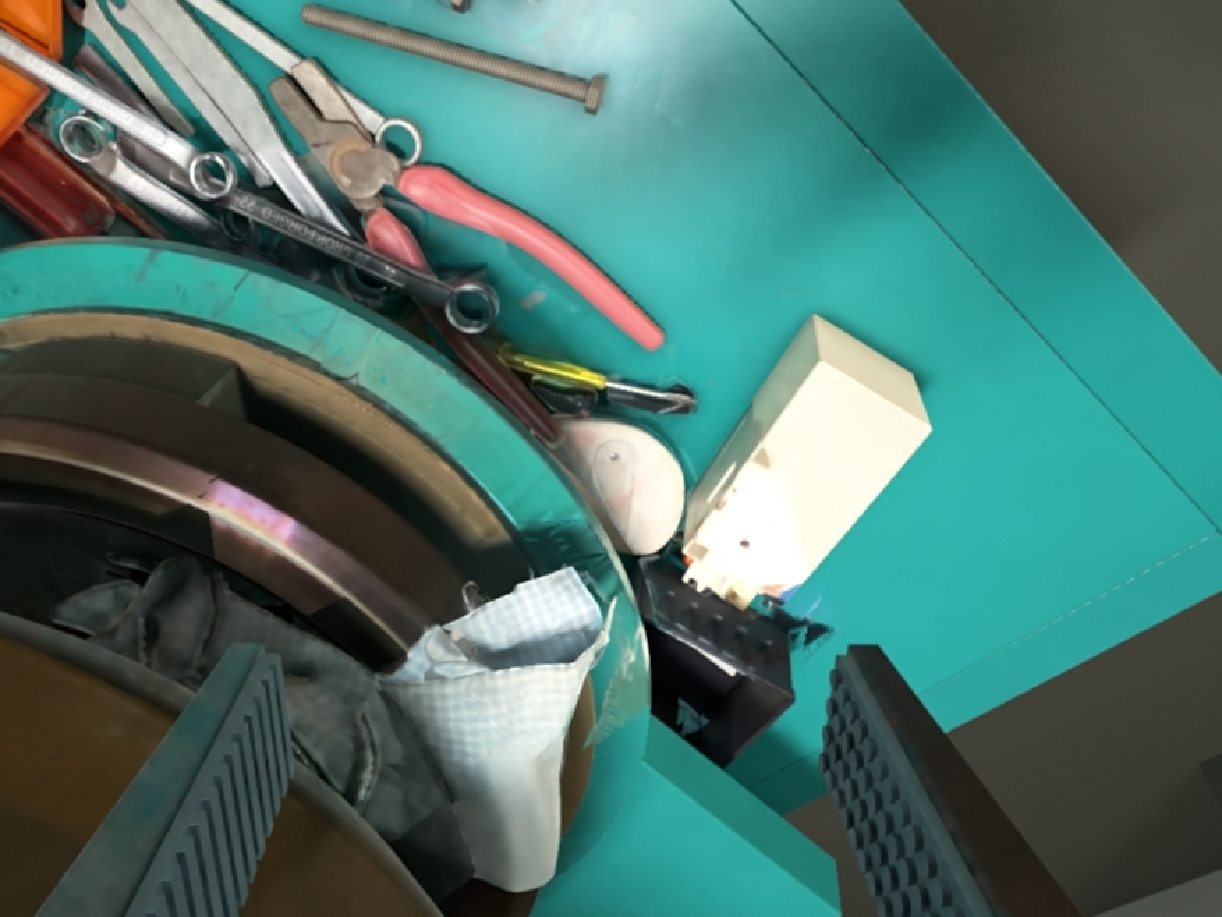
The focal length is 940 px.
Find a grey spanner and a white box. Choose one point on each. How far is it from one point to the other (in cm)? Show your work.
Grey spanner: pixel (117, 49), depth: about 47.7 cm
White box: pixel (768, 498), depth: about 48.5 cm
Difference in the image plane: about 40.3 cm
Depth difference = 48.5 - 47.7 = 0.8 cm
Distance = sqrt(difference in the image plane^2 + depth difference^2) = sqrt(40.3^2 + 0.8^2) = 40.3 cm
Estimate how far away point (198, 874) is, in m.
0.110
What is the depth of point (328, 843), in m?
0.264
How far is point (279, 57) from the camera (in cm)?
46.2
